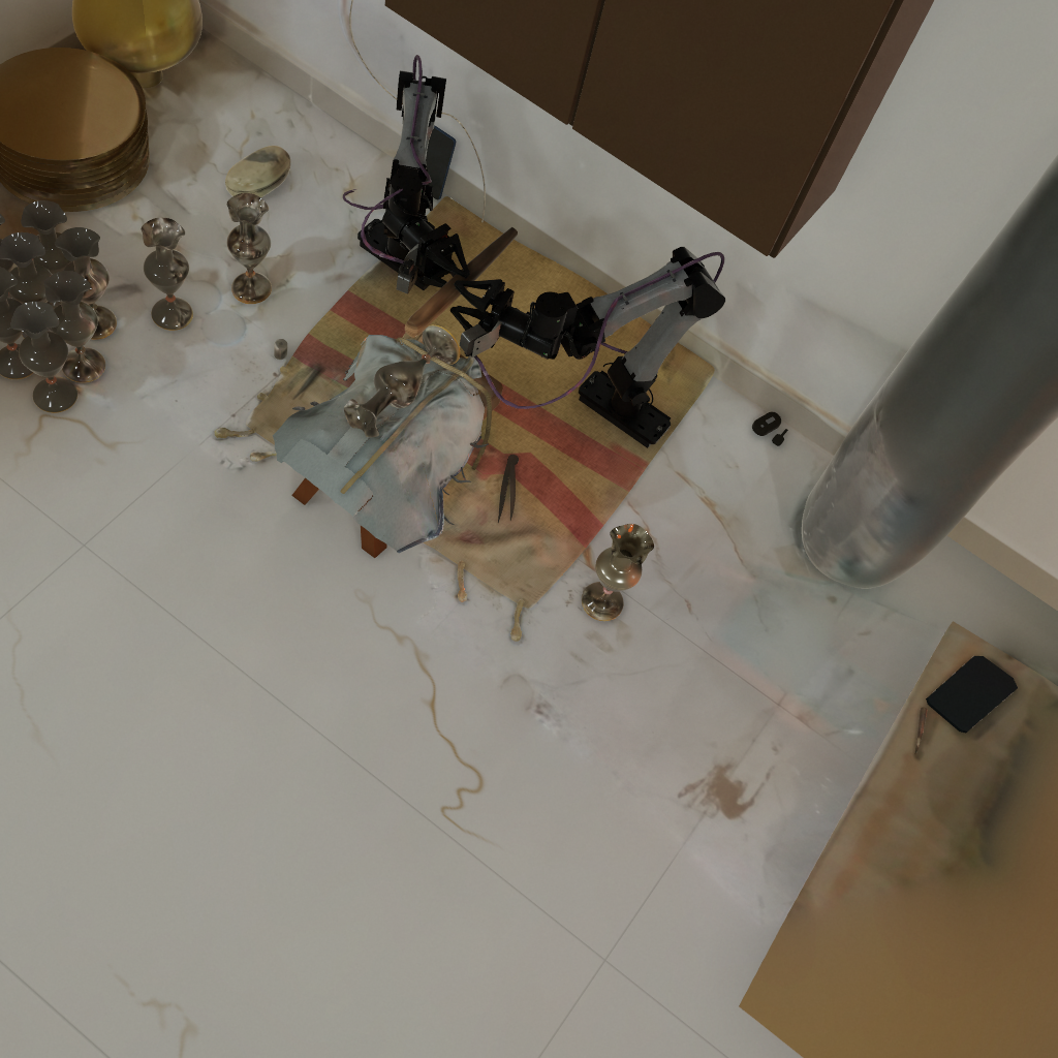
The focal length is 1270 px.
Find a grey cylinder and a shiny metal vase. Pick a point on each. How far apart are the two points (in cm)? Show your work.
Grey cylinder: at (950, 455), depth ≈ 213.4 cm
Shiny metal vase: at (630, 556), depth ≈ 230.8 cm
Difference across the image ≈ 55.3 cm
Depth difference = 230.8 − 213.4 = 17.4 cm
Total distance = √(difference across the image² + depth difference²) = √(55.3² + 17.4²) = 58.0 cm
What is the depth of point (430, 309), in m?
2.232
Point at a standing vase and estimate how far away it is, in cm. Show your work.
Location: (245, 237)
Opposite edges: (228, 248), (269, 248)
Apparent size = 269 − 228 = 41 px
True size ≈ 8.1 cm
Depth = focal length × true size / apparent size = 1270 × 8.1 / 41 = 250.9 cm
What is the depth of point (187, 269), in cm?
250.4
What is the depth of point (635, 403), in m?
2.547
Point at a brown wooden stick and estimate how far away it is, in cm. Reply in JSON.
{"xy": [429, 312], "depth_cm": 223.0}
